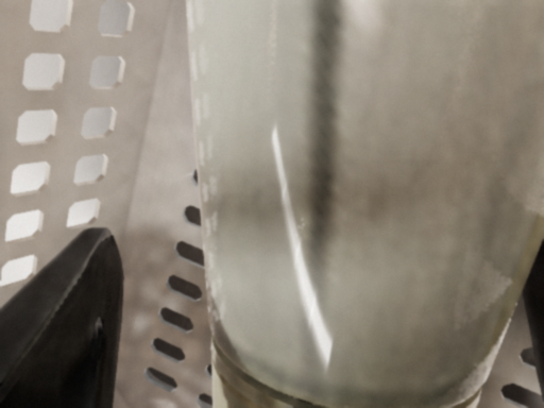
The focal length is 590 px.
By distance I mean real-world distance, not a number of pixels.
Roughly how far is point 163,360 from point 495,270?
3.86 inches

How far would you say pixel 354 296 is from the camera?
7.6 cm

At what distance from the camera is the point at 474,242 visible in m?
0.073

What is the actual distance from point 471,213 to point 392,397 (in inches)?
1.15

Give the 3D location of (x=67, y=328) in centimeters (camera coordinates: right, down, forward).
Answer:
(-2.4, 1.5, 7.0)

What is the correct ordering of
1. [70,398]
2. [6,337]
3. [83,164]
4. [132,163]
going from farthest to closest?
1. [83,164]
2. [132,163]
3. [70,398]
4. [6,337]

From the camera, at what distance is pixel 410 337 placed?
7.8 centimetres

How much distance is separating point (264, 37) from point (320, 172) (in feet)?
0.057

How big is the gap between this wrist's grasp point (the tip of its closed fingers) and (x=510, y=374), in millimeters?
54

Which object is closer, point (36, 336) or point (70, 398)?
point (36, 336)

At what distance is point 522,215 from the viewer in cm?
7.4

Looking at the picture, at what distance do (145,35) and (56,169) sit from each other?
0.104ft

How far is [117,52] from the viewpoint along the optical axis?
0.373 ft

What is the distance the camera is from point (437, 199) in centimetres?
7.0

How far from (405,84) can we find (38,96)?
2.69 inches

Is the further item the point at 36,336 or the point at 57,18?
the point at 57,18

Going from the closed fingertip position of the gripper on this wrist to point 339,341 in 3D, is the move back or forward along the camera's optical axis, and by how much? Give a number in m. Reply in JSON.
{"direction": "back", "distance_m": 0.018}

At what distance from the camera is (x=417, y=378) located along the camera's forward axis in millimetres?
81

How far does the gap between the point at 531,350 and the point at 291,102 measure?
9.1 cm

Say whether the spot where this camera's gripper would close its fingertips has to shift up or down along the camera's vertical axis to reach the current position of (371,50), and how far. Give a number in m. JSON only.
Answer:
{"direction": "up", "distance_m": 0.025}

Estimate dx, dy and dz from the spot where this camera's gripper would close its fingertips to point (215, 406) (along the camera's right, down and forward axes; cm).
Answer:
(-1.9, 2.7, 0.6)

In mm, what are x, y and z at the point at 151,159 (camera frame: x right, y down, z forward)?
(-27, -10, 132)

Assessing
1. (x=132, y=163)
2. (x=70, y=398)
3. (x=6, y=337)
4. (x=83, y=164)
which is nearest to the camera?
(x=6, y=337)

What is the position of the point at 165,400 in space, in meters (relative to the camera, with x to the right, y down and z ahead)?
(-0.028, 0.051, 0.154)

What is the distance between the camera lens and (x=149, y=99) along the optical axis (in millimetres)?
125

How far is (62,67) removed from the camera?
106 mm
